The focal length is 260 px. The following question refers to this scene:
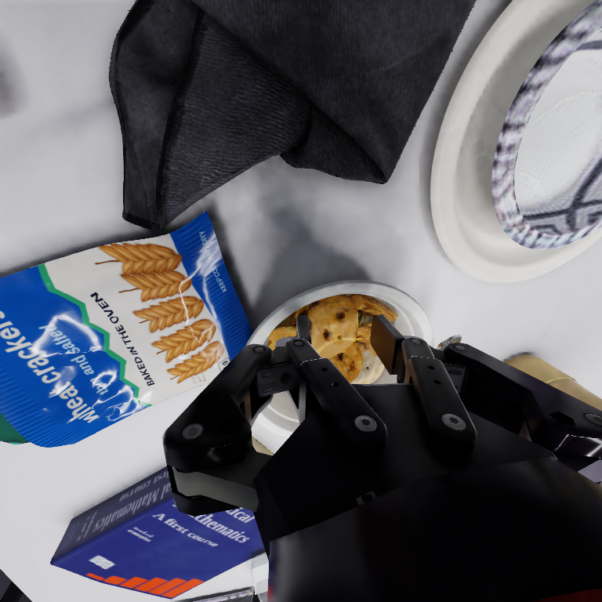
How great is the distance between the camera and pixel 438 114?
18.3 centimetres

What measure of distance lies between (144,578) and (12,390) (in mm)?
316

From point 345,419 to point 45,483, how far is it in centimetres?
38.8

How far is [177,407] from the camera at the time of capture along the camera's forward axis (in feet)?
0.859

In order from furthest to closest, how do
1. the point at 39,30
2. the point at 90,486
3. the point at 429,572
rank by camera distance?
the point at 90,486 > the point at 39,30 > the point at 429,572

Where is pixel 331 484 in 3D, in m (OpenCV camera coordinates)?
(0.007, 0.043, 0.061)

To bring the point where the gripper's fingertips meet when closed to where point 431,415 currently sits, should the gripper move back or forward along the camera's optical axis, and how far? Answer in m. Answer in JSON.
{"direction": "back", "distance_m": 0.097}

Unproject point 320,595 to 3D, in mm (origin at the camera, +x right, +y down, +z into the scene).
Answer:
(3, 41, 36)

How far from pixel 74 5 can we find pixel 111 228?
0.112 metres

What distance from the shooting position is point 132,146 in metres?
0.153

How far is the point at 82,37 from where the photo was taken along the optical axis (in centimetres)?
13.5

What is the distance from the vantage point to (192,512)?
0.074 meters

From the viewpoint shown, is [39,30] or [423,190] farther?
[423,190]

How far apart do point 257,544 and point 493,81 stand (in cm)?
52.4

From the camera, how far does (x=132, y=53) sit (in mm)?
135

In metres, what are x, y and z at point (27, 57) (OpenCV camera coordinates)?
(-0.144, -0.128, 0.135)

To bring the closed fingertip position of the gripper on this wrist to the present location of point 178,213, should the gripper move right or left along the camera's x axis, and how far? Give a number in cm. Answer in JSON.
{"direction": "left", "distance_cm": 10.1}

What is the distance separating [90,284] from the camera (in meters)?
0.171

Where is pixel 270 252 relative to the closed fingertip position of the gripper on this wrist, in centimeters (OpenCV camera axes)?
(-4.9, -5.6, 3.5)

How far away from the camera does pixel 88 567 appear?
286 mm

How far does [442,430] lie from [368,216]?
0.569 feet

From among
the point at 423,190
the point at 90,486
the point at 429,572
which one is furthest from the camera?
the point at 90,486

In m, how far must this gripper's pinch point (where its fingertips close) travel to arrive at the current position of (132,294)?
0.142

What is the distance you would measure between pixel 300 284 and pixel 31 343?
19.2 centimetres

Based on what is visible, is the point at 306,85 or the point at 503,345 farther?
the point at 503,345

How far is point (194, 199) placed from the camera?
6.11 inches

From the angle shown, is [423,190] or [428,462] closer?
[428,462]
